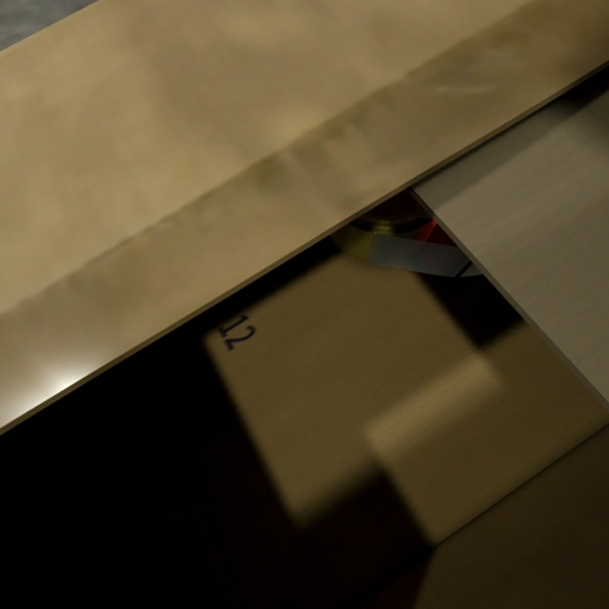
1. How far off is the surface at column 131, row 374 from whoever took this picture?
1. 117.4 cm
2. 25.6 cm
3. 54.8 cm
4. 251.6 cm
2
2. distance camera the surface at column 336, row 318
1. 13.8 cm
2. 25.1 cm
2
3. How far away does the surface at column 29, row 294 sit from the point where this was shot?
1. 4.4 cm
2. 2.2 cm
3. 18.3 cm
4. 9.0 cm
4
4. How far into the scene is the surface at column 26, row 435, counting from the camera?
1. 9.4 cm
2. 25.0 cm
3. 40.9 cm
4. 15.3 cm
2
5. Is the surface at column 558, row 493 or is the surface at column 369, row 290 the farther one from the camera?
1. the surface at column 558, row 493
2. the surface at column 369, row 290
2
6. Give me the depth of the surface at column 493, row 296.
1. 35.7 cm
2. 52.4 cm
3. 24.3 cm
3
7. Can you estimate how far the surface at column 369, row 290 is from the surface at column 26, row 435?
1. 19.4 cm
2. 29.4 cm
2
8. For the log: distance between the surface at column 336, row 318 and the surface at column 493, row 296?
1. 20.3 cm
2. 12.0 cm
2
